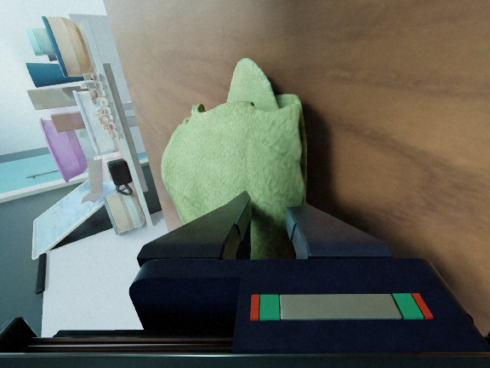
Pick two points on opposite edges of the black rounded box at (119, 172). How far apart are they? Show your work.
Actual size ≈ 14.5 cm
Edge pixels: (115, 160), (127, 195)
Apparent size = √((127 - 115)² + (195 - 160)²) = 37 px
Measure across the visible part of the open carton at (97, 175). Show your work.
Actual size ≈ 20.9 cm
Edge pixels: (85, 201), (108, 153)
Apparent size = √((108 - 85)² + (201 - 153)²) = 53 px
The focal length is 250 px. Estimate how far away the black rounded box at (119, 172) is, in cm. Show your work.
Distance from the camera = focal length · actual size / apparent size = 250 · 14.5 / 37 = 98.0 cm
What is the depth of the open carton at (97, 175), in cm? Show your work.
Distance from the camera = focal length · actual size / apparent size = 250 · 20.9 / 53 = 98.6 cm
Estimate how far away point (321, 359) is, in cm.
4.0
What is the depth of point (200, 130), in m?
0.16
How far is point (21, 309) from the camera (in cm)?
73.6
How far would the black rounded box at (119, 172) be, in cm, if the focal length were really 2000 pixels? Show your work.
Distance from the camera = focal length · actual size / apparent size = 2000 · 14.5 / 37 = 783.8 cm
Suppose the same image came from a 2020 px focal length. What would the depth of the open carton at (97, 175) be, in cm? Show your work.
Distance from the camera = focal length · actual size / apparent size = 2020 · 20.9 / 53 = 796.6 cm
